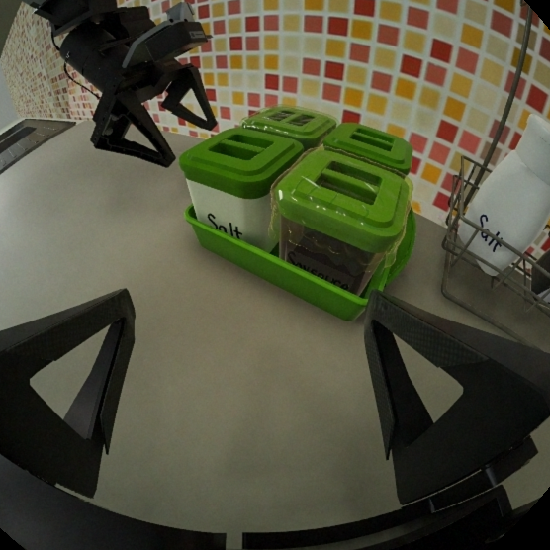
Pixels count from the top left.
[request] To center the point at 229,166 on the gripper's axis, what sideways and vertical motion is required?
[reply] Left 1.2cm, then up 3.9cm
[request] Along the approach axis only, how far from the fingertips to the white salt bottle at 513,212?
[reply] 3.4cm
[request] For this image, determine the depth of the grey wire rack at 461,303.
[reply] 16.9cm
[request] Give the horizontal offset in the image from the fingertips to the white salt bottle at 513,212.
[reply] Right 17.5cm
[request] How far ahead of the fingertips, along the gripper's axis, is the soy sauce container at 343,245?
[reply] 3.7cm
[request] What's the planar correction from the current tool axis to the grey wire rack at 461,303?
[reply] Right 18.1cm, then down 5.4cm
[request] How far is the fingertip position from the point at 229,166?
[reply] 8.9cm
